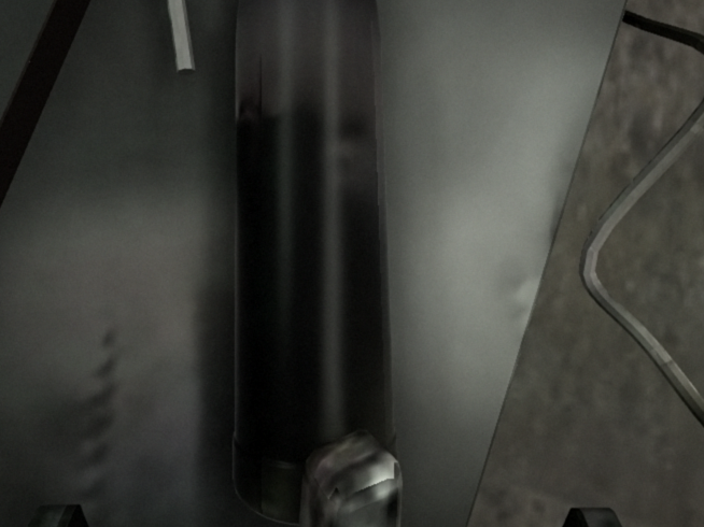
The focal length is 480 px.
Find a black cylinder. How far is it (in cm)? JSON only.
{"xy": [343, 489], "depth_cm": 8.6}
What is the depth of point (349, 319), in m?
0.11
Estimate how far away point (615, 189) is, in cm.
102.0
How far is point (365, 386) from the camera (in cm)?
10.7
